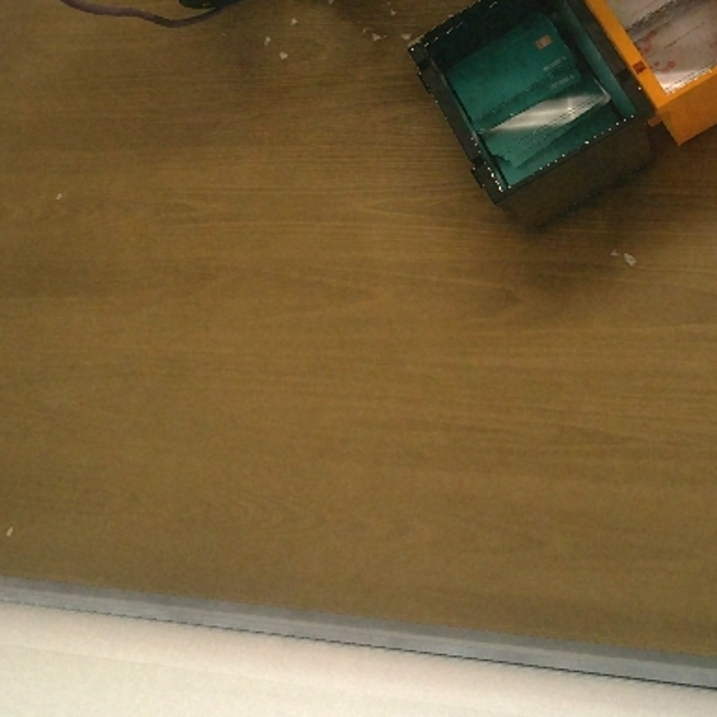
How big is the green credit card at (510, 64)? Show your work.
True span ≈ 8.5 cm
Edges: (459, 96), (558, 35)
Span in pixels = √((558 − 459)² + (96 − 35)²) = 116 px
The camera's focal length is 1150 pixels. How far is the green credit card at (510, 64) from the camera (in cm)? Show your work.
Distance from the camera = focal length × true span ÷ span in pixels = 1150 × 8.5 ÷ 116 = 84.3 cm
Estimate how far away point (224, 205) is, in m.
0.92
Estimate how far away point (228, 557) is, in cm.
83.0
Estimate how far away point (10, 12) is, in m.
1.05
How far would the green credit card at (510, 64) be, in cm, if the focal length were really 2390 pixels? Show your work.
Distance from the camera = focal length × true span ÷ span in pixels = 2390 × 8.5 ÷ 116 = 175.1 cm
